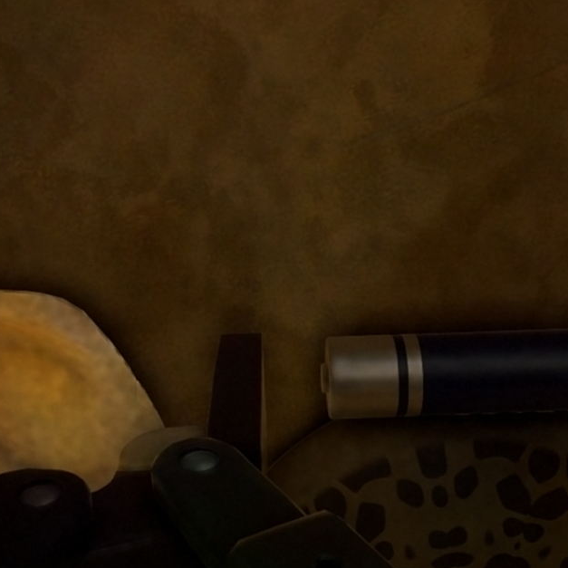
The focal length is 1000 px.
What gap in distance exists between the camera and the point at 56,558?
0.108m

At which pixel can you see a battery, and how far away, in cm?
(452, 367), 16.8 cm

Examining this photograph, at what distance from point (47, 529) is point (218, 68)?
8.2 cm

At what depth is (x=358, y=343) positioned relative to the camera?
0.171 metres

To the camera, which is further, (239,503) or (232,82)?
(232,82)

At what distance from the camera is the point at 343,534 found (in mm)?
99

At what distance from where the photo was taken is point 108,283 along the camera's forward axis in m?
0.174

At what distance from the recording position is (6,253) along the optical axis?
0.560ft

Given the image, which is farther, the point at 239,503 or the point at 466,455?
the point at 466,455

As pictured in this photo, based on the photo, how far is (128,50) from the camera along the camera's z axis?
0.522ft

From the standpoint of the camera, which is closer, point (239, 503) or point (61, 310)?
point (239, 503)

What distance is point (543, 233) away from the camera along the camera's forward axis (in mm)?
174

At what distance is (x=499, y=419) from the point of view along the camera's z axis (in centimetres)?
17.9

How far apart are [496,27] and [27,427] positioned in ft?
0.335

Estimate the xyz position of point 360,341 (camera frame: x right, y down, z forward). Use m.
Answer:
(0.013, 0.010, 0.171)

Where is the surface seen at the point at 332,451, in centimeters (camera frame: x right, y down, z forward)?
(0.9, 3.0, 18.1)

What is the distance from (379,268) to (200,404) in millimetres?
41

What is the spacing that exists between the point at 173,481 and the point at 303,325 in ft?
0.219
